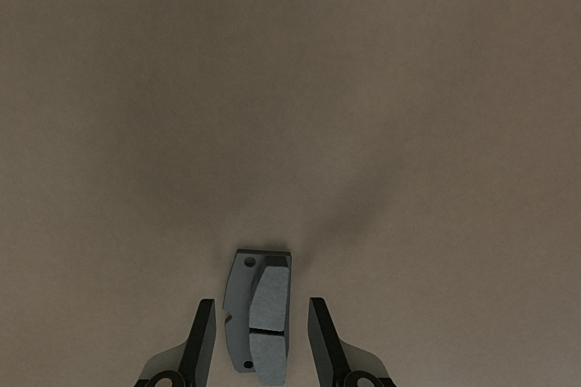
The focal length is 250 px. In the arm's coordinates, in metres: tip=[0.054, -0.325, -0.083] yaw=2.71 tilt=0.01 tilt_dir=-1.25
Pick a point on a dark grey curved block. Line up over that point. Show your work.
Dark grey curved block: pixel (261, 337)
Going straight down, the gripper lands at: (261, 293)
Gap right in the image ≈ 0.000 m
Gap up in the image ≈ -0.030 m
Image right, in the arm's axes = (cos(yaw), sin(yaw)) = (cos(2.71), sin(2.71)) = (-0.908, 0.418)
Image up, in the arm's axes = (-sin(yaw), cos(yaw)) = (-0.418, -0.908)
Move = gap right * image right + gap up * image up = 0.000 * (-0.908, 0.418) + (-0.030) * (-0.418, -0.908) = (0.013, 0.027) m
New position = tip + move = (0.054, -0.325) + (0.013, 0.027) = (0.067, -0.298) m
Distance to move = sqrt(0.013^2 + 0.027^2) = 0.030 m
Lined up to begin with (within 0.02 m)? 0.030 >= 0.02, so no
